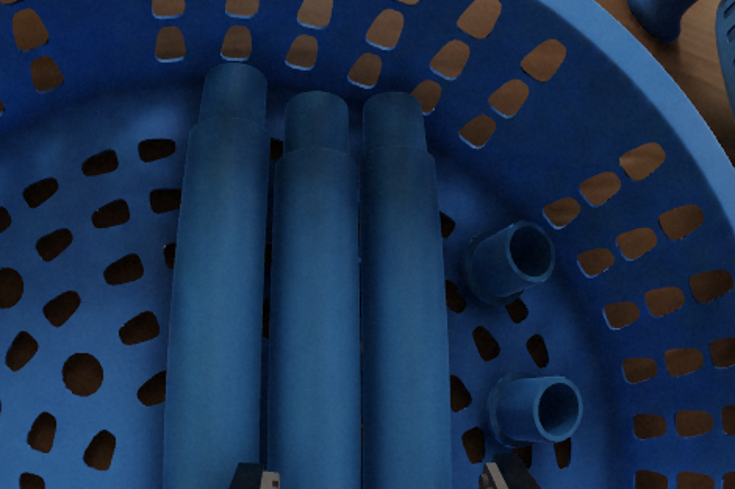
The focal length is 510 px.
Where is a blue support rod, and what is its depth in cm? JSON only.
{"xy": [191, 483], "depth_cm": 9.3}
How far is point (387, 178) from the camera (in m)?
0.12
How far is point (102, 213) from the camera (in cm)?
12.9
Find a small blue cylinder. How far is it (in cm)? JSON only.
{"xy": [554, 399], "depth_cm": 12.4}
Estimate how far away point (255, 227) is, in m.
0.12
